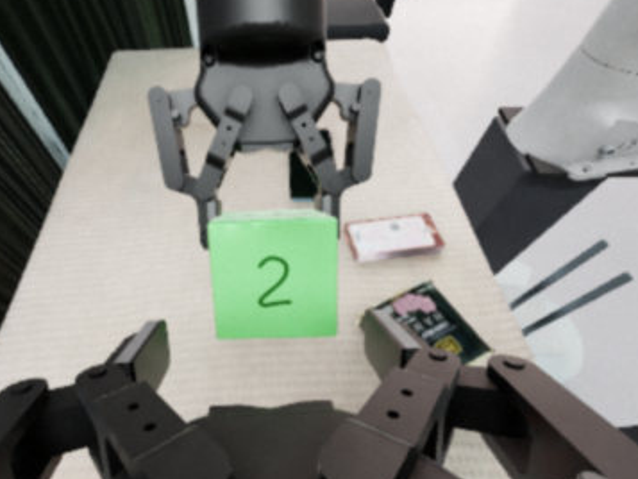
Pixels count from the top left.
**What's the range from the camera to the green number cube at pixel [292, 272], in millimetres?**
Roughly 182 millimeters from the viewpoint.

**How far away does the spot at [367, 0] sit from the point where this was shot, in millimetres?**
Somewhere near 1518 millimeters.

**ok so the spot at [226, 77] and the spot at [529, 192], which one is further away from the camera in this shot**
The farther one is the spot at [529, 192].

**Check whether the distance from the camera to the spot at [295, 133] exceeds 100 millimeters.**
Yes.

**distance from camera to the spot at [581, 50], in millimetres?**
Looks like 537 millimeters.

**Tell me the distance from the camera to the spot at [272, 276]. Give it in millimetres.**
The spot at [272, 276] sits about 181 millimeters away.

**Estimate depth: the spot at [49, 306]. Give it in millimetres.**
The spot at [49, 306] sits about 355 millimeters away.

